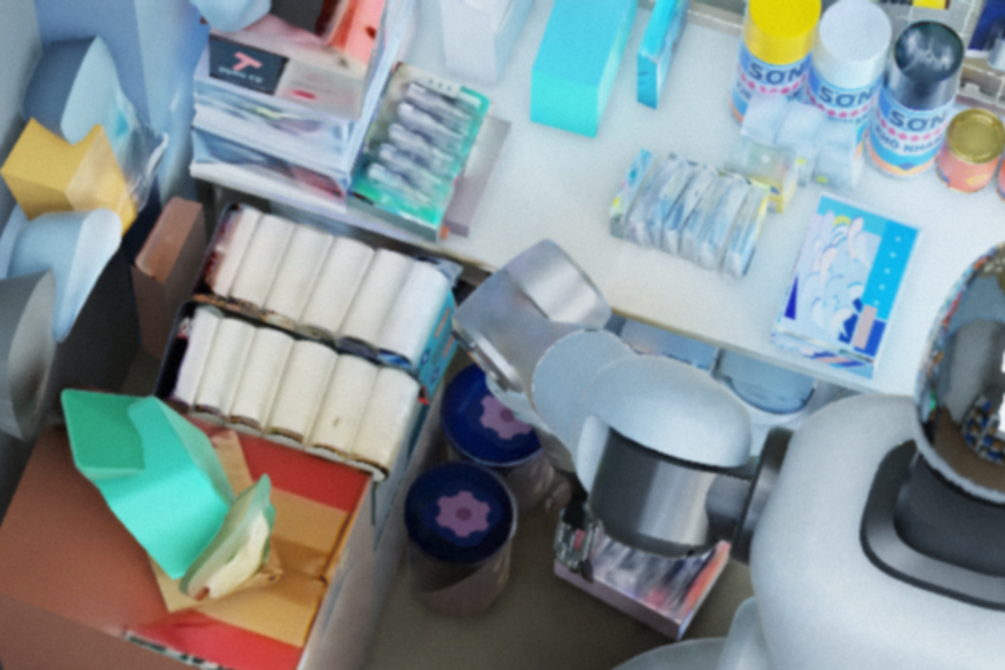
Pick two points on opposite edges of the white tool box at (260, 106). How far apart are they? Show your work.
Actual span ≈ 16.0 cm
Endpoints: (194, 68), (344, 156)
Span in the image = √((344 − 194)² + (156 − 68)²) = 174 px
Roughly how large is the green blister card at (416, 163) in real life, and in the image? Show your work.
Actual span ≈ 14.6 cm
Endpoints: (393, 225), (448, 81)
Span in the image = √((448 − 393)² + (225 − 81)²) = 154 px
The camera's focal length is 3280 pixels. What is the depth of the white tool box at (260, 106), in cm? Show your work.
Depth = focal length × actual span ÷ span in the image = 3280 × 16.0 ÷ 174 = 301.6 cm
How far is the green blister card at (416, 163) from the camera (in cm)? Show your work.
Depth = focal length × actual span ÷ span in the image = 3280 × 14.6 ÷ 154 = 311.0 cm
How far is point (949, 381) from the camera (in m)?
2.049
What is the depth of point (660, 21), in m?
3.005
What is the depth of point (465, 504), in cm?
317.0
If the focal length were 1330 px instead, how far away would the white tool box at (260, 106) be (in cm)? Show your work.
Depth = focal length × actual span ÷ span in the image = 1330 × 16.0 ÷ 174 = 122.3 cm
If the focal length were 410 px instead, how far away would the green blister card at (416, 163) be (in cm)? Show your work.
Depth = focal length × actual span ÷ span in the image = 410 × 14.6 ÷ 154 = 38.9 cm
